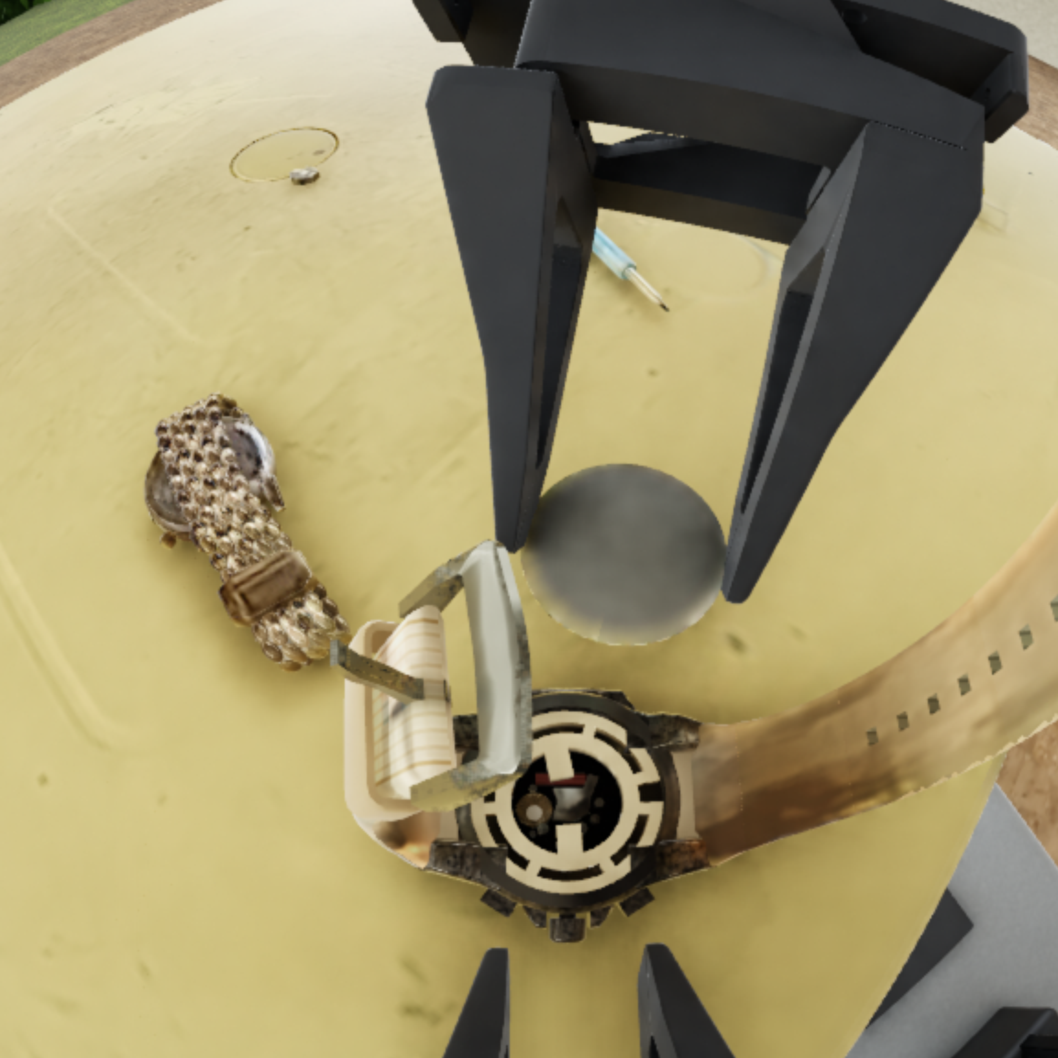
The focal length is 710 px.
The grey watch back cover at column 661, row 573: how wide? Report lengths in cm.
4
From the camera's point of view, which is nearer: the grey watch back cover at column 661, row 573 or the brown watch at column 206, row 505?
grey watch back cover
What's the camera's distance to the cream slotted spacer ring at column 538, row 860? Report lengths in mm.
112
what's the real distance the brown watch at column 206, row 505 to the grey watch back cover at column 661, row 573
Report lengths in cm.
11
